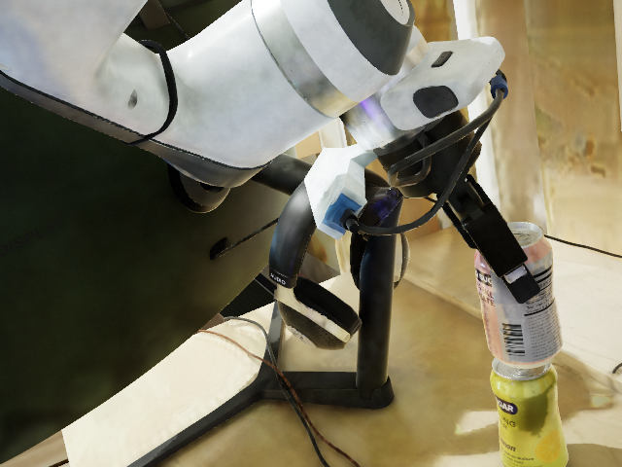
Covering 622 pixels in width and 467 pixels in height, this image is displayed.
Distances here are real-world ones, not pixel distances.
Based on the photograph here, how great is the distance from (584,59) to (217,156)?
0.716m

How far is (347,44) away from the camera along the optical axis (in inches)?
15.73

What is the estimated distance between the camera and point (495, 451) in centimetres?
74.0

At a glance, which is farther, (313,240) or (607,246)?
(313,240)

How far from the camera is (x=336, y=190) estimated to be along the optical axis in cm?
50.3

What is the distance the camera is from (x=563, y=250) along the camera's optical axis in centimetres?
112.0

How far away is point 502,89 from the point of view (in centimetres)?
48.7

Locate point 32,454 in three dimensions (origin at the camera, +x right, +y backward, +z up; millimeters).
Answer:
(-688, -1727, -546)

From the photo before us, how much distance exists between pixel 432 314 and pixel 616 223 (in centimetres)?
29.9

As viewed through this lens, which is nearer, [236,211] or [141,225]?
[141,225]

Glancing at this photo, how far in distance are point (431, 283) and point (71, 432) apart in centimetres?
57.4

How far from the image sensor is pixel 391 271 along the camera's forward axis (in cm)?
78.1

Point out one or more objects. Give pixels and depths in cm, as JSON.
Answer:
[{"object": "headphones", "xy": [333, 316], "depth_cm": 76.4}]

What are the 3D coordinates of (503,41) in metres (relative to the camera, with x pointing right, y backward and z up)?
(0.332, -1.204, 0.331)

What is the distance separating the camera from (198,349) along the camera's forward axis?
110.5 centimetres

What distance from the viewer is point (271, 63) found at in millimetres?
413

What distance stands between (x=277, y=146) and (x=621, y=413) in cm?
52.7
